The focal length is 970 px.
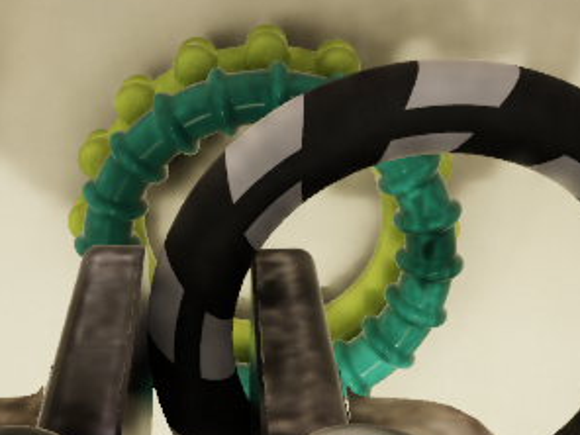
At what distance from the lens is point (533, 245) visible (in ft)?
0.598

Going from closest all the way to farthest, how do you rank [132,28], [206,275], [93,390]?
[93,390] < [206,275] < [132,28]

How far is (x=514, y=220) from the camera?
0.591 ft

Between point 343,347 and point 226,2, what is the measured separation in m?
0.062

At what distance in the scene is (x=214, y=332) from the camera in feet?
0.326

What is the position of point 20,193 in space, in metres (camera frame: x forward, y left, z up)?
(0.176, 0.050, 0.004)

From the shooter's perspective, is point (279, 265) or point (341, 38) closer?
point (279, 265)

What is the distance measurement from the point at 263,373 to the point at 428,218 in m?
0.078

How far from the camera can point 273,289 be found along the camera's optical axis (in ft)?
0.309

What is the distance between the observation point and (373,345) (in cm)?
16.3

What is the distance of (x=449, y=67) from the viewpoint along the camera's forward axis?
93mm

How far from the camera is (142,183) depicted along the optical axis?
152 mm

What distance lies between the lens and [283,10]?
16.4 cm

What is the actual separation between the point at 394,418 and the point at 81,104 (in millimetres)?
107

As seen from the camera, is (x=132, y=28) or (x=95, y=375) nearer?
(x=95, y=375)

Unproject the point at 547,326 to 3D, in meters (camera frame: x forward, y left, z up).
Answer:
(0.189, -0.049, -0.021)

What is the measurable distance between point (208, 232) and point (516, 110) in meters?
0.031
